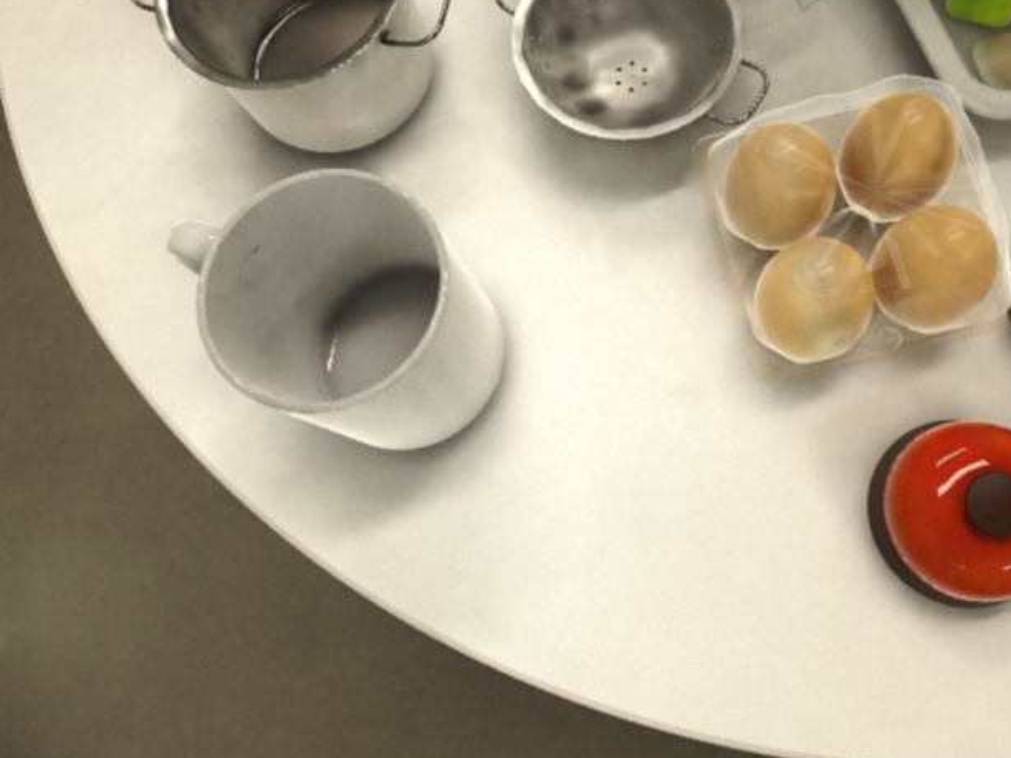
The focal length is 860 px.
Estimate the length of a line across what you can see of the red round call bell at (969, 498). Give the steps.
True size ≈ 7.2 cm
Edge pixels: (969, 420), (969, 608)
Size in the image = 608 - 420 = 188 px
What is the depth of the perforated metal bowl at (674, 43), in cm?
35.7
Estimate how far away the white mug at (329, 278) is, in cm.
31.6
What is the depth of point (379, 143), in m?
0.394
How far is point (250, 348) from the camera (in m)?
0.299
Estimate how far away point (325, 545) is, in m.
0.347
